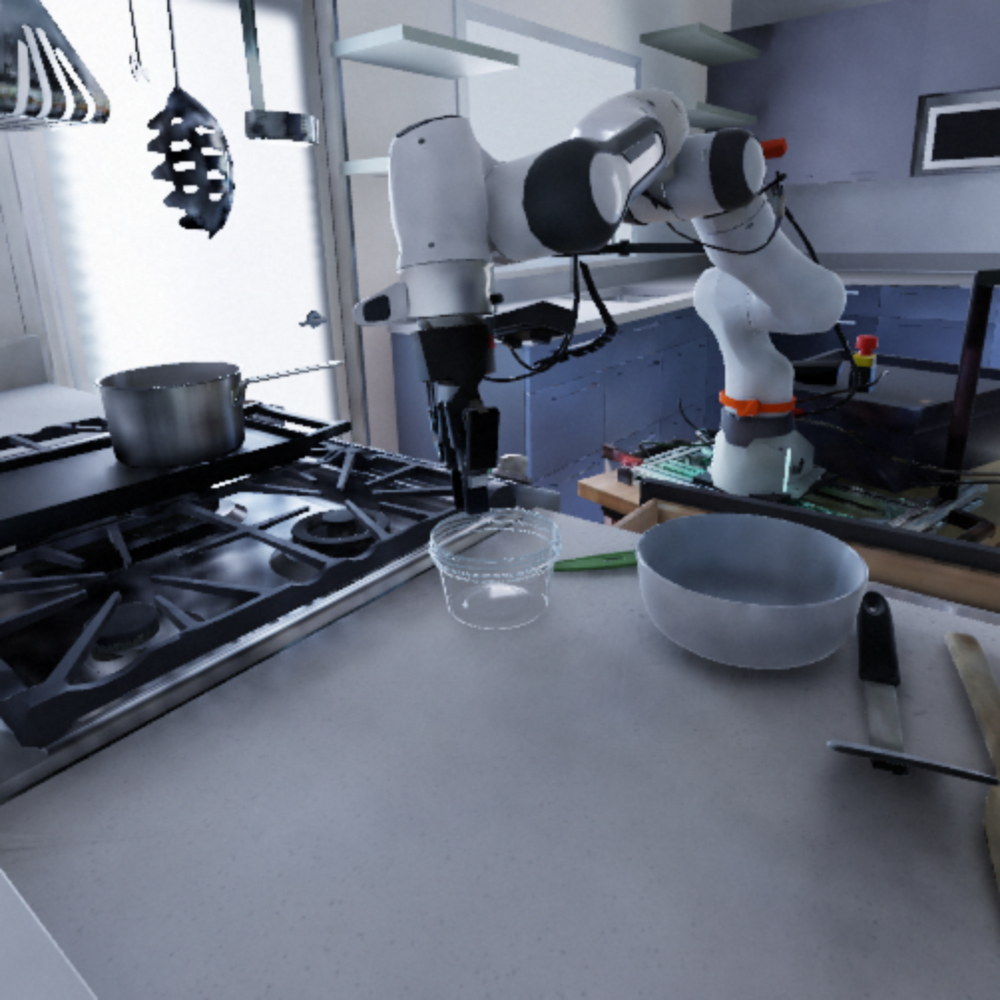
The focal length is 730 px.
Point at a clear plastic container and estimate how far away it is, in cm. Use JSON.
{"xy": [497, 568], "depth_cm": 59.4}
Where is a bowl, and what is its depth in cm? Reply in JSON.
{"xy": [750, 570], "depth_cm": 67.7}
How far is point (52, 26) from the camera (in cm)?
42.2
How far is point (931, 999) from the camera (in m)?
0.32
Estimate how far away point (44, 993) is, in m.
0.24
